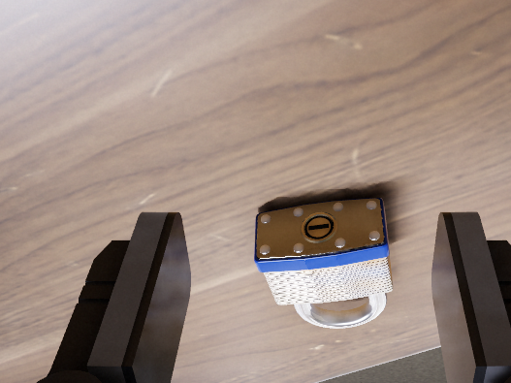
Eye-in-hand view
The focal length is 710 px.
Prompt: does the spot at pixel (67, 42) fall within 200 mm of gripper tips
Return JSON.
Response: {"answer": true}

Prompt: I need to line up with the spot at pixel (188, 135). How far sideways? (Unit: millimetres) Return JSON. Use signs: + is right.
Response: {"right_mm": -47}

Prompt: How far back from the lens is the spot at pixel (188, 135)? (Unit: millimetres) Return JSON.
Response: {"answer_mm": 257}

